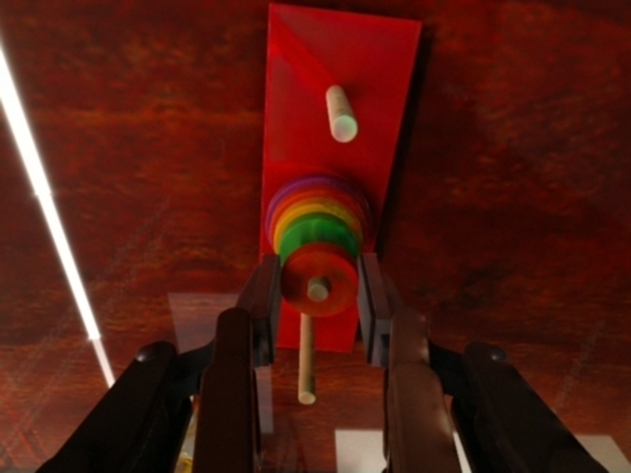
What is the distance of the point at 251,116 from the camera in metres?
0.172

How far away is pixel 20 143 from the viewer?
0.585 ft

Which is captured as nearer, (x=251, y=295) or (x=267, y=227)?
(x=251, y=295)

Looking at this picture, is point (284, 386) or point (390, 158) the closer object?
point (390, 158)

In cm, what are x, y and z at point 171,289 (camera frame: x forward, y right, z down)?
(22.2, -8.6, 3.2)

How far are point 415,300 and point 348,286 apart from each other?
3.96 inches

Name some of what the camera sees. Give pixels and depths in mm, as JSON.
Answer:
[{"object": "purple large hanoi block", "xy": [349, 185], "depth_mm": 171}, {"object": "yellow block", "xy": [308, 202], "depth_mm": 158}, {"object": "orange hanoi block", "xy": [344, 269], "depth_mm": 136}]

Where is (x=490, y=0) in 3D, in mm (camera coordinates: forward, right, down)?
(149, 70, -95)

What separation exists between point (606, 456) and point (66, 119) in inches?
17.72

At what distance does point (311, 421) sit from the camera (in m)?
0.285

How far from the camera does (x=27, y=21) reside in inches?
6.03

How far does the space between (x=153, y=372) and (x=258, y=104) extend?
0.124 m

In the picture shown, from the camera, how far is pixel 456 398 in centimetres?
10.5

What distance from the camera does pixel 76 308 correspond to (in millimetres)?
230

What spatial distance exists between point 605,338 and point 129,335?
0.309 meters

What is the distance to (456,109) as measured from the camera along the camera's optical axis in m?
0.170

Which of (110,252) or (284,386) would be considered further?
(284,386)

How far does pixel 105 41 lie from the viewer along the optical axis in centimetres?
15.7
